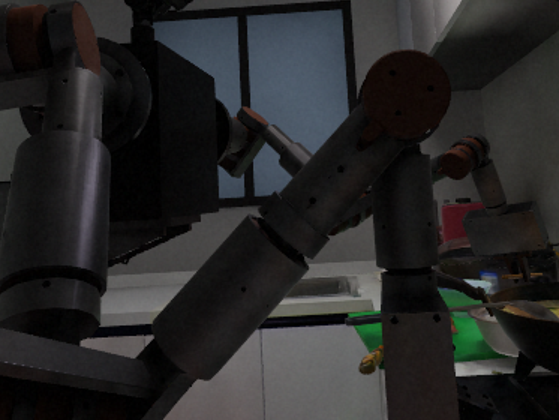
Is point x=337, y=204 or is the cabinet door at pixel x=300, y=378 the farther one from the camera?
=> cabinet door at pixel x=300, y=378
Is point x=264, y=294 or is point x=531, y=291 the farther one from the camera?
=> point x=531, y=291
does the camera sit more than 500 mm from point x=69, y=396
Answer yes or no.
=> no
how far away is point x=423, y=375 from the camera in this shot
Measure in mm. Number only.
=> 348
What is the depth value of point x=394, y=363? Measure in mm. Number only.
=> 351
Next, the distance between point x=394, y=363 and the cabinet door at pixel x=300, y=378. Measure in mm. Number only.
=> 1646
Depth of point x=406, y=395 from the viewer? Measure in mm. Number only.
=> 351
